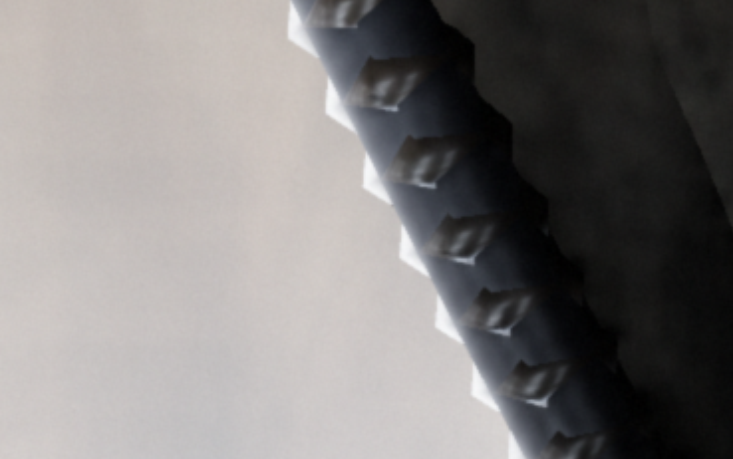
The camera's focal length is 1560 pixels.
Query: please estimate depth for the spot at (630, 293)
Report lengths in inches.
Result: Roughly 1.1 inches from the viewpoint.
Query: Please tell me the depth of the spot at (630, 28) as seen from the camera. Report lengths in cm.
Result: 2.7 centimeters from the camera.
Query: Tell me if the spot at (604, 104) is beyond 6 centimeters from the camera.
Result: No
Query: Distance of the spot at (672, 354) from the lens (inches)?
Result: 1.1 inches or so.
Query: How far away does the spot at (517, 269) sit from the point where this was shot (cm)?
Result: Close to 2.7 centimeters.
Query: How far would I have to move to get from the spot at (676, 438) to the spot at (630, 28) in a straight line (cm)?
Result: They're about 0.7 centimeters apart.
